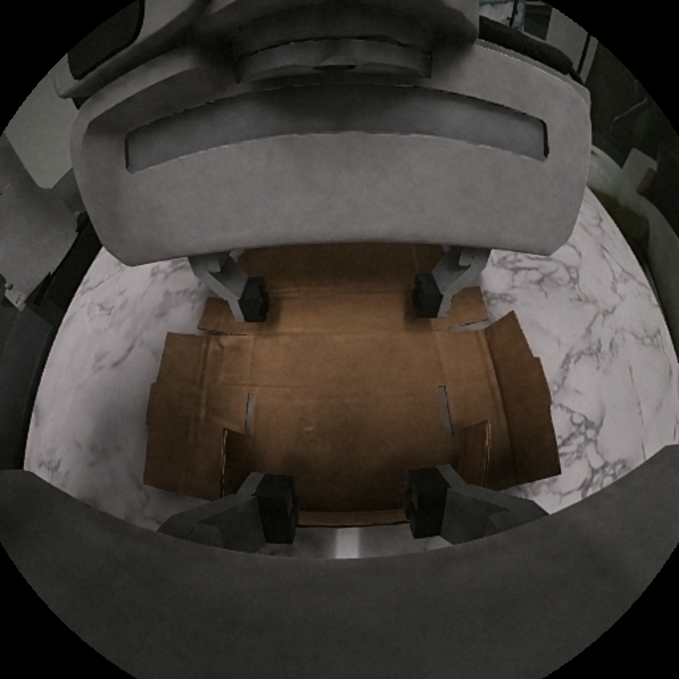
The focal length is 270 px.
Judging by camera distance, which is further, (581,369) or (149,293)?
(149,293)

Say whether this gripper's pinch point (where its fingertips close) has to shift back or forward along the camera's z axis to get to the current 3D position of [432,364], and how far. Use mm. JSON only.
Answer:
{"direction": "forward", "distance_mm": 69}

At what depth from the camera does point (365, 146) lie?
6.4cm

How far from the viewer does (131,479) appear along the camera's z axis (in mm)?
121

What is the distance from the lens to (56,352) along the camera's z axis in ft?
0.53

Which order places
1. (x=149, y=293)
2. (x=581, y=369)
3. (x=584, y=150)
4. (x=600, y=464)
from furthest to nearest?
(x=149, y=293), (x=581, y=369), (x=600, y=464), (x=584, y=150)

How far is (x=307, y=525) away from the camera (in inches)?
3.44

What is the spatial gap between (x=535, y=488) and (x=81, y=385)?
1.085 ft

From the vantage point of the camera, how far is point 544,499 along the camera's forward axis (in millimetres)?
111

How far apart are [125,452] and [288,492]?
0.14 meters

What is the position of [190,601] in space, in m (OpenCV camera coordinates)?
(-0.019, 0.033, 0.019)

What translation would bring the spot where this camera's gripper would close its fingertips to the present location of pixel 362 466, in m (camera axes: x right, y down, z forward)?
(0.007, 0.012, 0.042)

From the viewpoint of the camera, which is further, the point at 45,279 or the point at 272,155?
the point at 45,279

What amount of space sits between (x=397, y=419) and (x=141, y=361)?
0.17m

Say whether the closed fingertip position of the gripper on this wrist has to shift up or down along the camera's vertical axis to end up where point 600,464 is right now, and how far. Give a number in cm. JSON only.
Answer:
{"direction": "down", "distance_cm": 3.7}

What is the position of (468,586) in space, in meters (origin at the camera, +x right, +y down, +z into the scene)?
(0.016, 0.031, 0.022)

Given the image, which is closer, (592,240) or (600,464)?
(600,464)

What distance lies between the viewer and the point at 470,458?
0.11m

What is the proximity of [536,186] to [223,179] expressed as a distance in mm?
105

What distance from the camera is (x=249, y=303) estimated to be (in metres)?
0.12

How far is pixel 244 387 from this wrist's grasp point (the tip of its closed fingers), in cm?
9.0

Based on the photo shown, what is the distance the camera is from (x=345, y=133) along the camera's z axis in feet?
0.20

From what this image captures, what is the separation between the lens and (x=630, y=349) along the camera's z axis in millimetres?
149

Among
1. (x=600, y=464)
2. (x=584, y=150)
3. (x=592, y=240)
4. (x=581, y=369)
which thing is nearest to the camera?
(x=584, y=150)

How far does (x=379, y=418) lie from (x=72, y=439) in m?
0.23

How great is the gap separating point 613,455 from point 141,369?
1.141 feet

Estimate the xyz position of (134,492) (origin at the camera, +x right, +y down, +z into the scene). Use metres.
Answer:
(-0.128, 0.096, 0.118)
